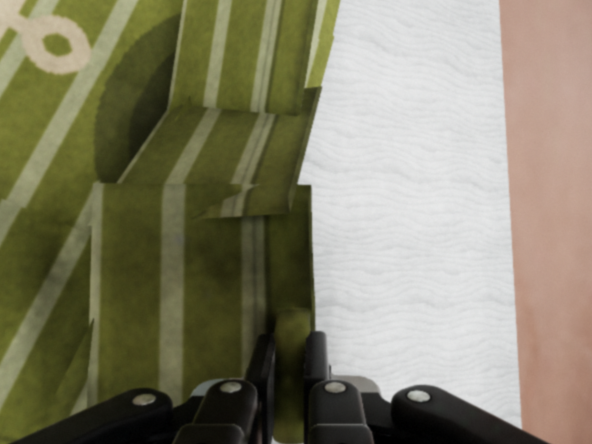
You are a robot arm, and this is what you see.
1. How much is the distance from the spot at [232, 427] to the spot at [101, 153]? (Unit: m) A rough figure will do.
around 0.16 metres
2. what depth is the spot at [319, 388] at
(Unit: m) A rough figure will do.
around 0.12 metres
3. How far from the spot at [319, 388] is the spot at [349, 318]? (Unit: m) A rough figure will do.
around 0.18 metres
